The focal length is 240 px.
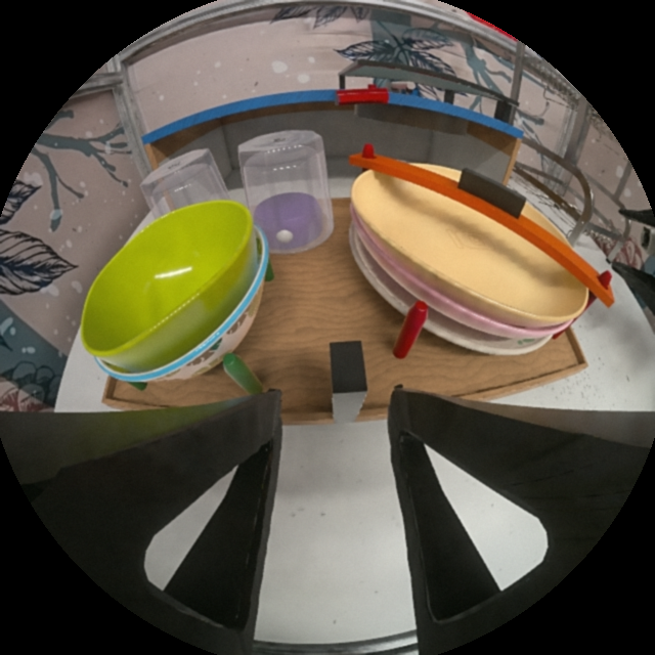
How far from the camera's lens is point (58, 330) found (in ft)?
0.647

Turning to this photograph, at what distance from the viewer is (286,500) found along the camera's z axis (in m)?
0.121

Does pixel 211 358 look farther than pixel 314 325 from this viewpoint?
No

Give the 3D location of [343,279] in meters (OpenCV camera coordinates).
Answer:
(0.012, -0.036, 0.177)

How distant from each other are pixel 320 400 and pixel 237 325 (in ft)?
0.202

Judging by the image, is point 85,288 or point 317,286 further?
point 85,288

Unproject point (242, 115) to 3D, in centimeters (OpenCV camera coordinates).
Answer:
(-15.3, -38.0, 28.6)

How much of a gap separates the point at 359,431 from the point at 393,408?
0.094 m

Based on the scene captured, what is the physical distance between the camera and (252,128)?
0.312 metres

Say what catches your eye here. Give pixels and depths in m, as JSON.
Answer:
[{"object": "orange bar", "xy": [483, 200], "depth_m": 0.126}, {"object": "metal dish rack", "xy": [576, 232], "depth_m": 0.200}, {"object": "clear cup", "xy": [289, 160], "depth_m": 0.132}, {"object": "pink plate", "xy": [527, 332], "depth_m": 0.090}]

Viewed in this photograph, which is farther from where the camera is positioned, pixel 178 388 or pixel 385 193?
pixel 385 193

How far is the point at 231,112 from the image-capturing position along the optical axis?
0.466ft

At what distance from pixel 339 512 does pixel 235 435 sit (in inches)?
5.24

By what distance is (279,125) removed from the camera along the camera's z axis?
1.032 ft

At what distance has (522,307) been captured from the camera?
0.388 feet

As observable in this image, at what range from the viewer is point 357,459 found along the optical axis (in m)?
0.135

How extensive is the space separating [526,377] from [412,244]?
127mm

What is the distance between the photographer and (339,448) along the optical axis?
0.458 ft
